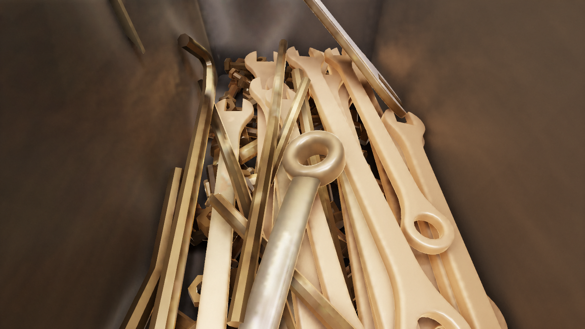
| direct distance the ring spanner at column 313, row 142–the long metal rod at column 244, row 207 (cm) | 3.1 |
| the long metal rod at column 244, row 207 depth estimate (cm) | 9.6 |
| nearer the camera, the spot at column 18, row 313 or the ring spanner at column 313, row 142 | spot at column 18, row 313 |
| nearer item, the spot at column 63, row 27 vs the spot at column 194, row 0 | spot at column 63, row 27 |
